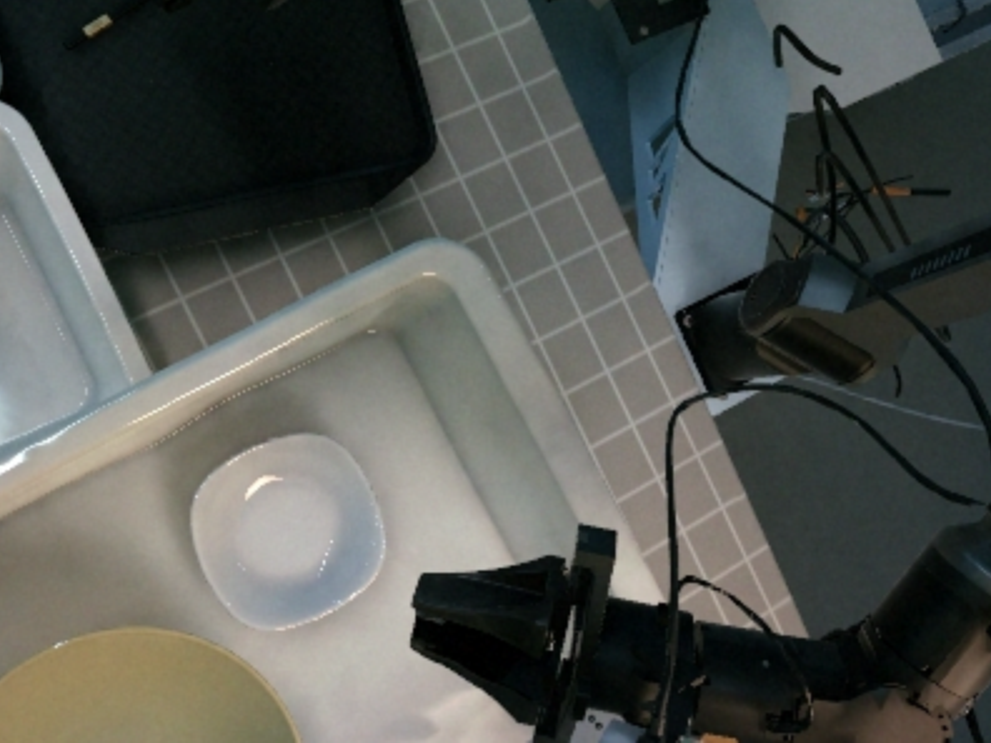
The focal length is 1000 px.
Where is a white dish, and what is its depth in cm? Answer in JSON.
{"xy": [316, 534], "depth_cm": 71.8}
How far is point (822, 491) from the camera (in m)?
1.718
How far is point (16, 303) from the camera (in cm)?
68.5
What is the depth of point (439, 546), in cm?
74.8
